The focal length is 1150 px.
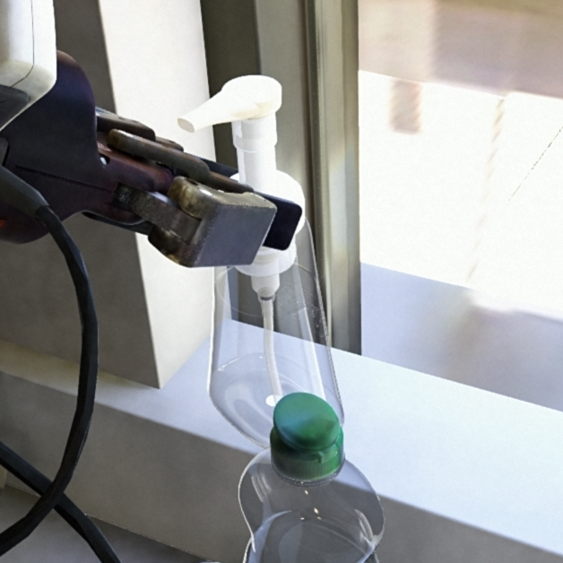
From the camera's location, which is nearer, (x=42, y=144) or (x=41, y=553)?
(x=42, y=144)

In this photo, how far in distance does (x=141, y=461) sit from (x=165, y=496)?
27 mm

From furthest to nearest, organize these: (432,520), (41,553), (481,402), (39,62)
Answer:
1. (41,553)
2. (481,402)
3. (432,520)
4. (39,62)

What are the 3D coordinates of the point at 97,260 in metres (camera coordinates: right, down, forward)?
(-0.100, -0.011, 0.625)

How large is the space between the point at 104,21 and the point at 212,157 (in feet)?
0.45

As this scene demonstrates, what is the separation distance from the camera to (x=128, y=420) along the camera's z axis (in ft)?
2.13

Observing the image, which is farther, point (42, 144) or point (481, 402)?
point (481, 402)

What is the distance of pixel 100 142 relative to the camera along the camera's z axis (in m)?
0.44

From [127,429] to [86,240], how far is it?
0.372 feet

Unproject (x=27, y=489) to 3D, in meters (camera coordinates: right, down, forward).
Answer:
(-0.164, 0.134, 0.743)

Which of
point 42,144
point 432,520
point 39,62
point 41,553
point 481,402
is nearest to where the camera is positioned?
point 39,62

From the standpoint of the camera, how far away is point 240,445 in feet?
2.03

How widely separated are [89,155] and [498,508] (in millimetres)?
288

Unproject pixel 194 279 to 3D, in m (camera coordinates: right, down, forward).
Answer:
(-0.050, -0.001, 0.668)

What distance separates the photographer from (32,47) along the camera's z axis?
12.82 inches

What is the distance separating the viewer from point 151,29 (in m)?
0.57

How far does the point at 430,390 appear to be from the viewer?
0.65m

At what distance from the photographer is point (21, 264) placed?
2.159ft

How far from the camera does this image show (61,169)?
40.0cm

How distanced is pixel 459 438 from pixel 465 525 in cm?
6.1

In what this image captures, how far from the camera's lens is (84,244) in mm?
623

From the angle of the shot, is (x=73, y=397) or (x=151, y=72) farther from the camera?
(x=73, y=397)

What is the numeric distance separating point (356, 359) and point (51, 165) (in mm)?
314
